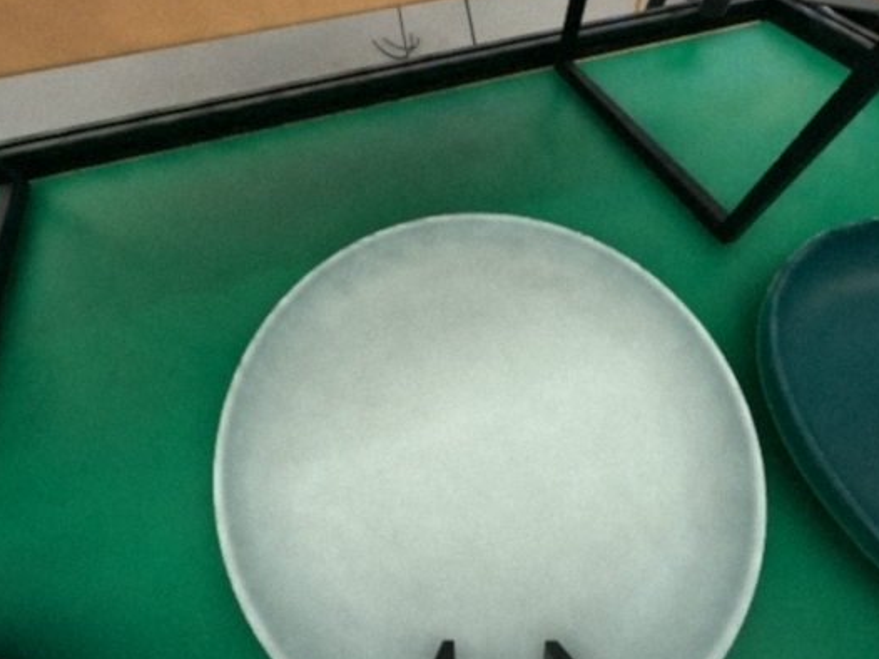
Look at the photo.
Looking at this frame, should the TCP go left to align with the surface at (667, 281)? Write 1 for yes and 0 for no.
0
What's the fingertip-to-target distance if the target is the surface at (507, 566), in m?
0.034 metres
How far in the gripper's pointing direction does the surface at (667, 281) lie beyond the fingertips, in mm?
122 millimetres
